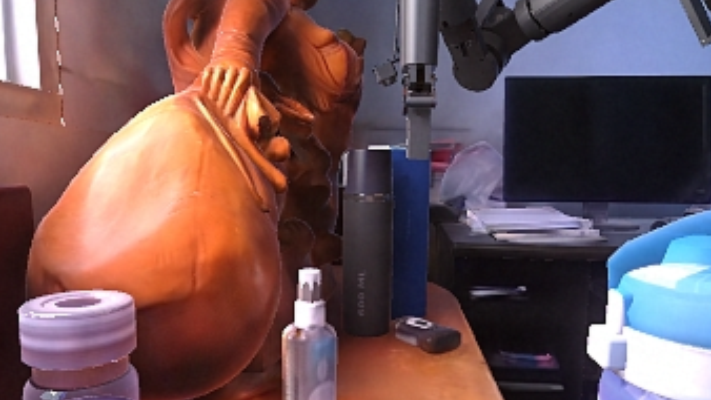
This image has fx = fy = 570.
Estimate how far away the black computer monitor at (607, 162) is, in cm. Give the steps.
Real span ≈ 37.2 cm
Endpoints: (607, 75), (607, 231)
Apparent span = 231 - 75 = 156 px
Distance from the camera = focal length * real span / apparent span = 570 * 37.2 / 156 = 135.9 cm
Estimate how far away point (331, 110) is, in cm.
88.0
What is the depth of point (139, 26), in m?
0.792
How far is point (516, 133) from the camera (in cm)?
137.4
